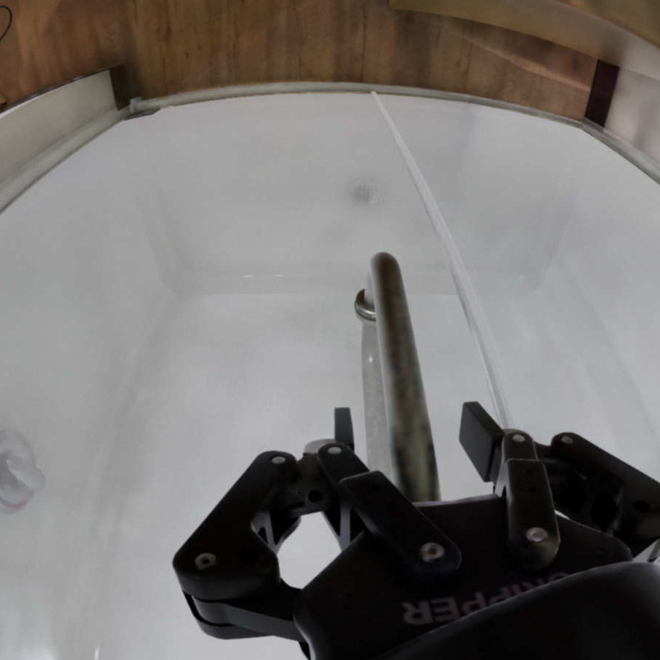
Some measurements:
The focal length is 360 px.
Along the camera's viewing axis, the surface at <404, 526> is 7 centimeters out.
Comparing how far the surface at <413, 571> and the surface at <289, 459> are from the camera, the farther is the surface at <289, 459>.
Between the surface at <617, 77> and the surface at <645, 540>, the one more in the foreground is the surface at <645, 540>.
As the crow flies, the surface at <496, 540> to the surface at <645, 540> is 5 centimeters.
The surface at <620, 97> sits 70 centimeters from the camera.
